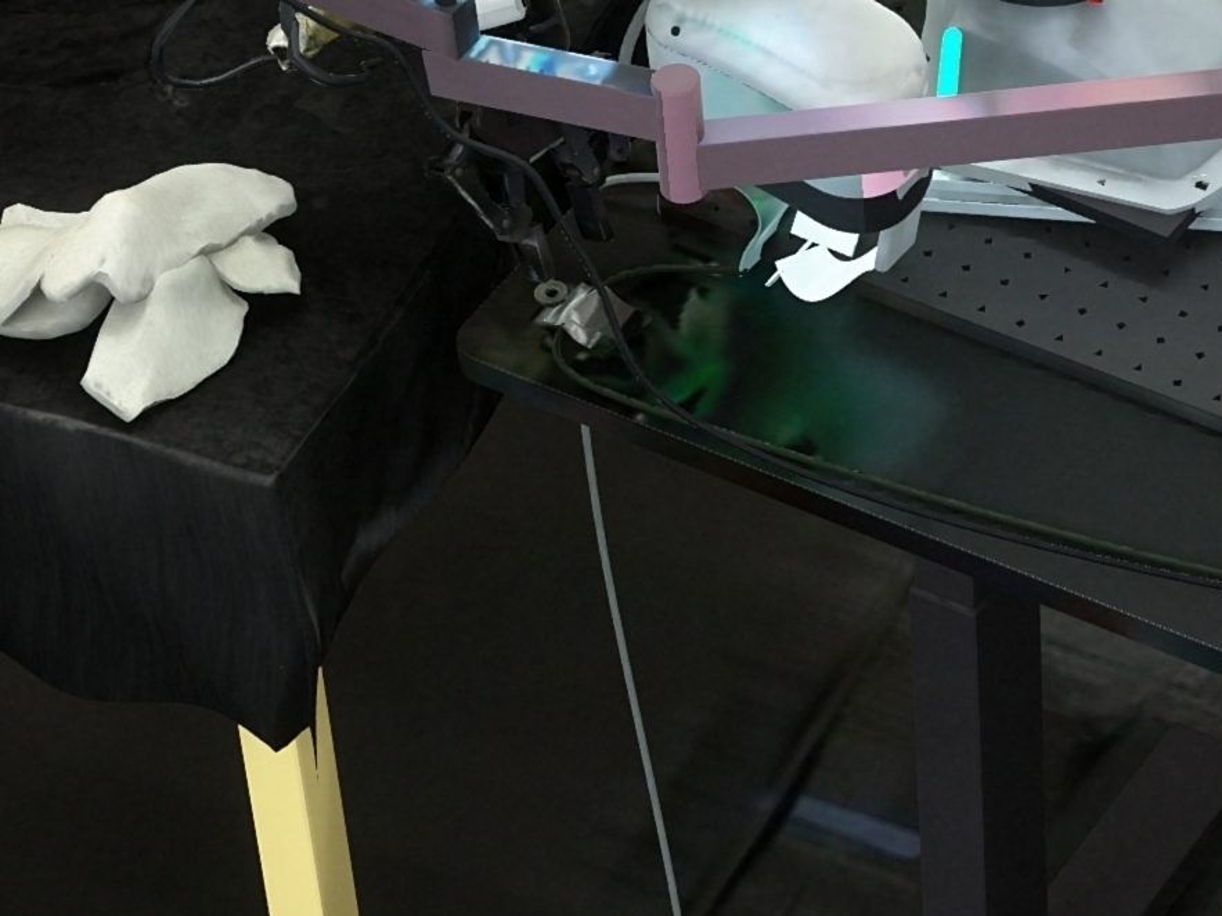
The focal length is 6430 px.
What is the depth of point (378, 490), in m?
3.650
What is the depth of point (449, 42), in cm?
311.5
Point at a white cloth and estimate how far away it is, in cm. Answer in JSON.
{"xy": [162, 253], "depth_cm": 356.6}
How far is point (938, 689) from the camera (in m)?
4.041
